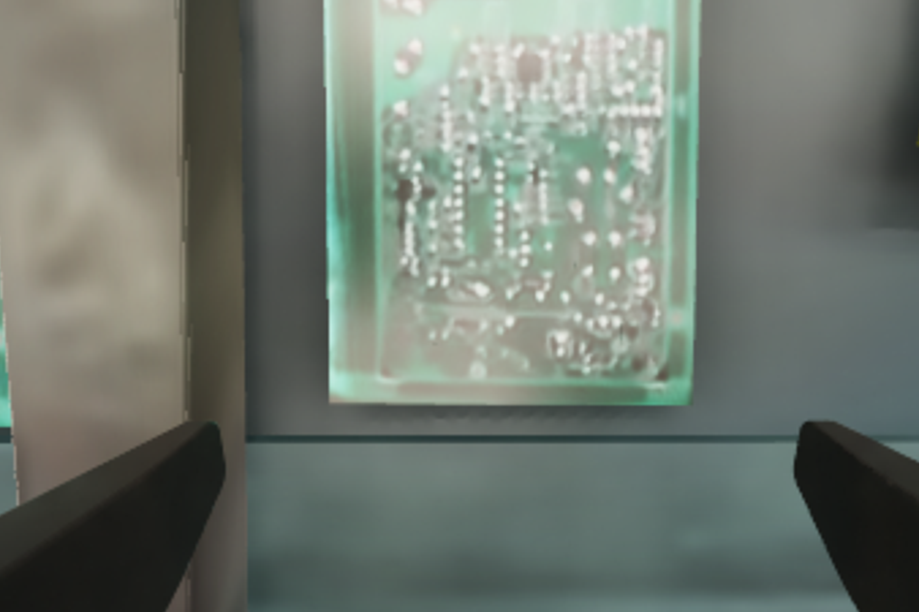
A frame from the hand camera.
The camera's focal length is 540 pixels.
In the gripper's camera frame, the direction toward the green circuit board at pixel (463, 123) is up.
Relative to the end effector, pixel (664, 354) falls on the right.
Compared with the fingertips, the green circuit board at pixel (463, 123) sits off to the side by 0.010 m to the left.
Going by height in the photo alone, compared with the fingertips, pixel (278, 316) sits higher.
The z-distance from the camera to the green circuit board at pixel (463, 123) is 0.122 m.
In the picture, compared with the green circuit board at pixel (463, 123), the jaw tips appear lower.
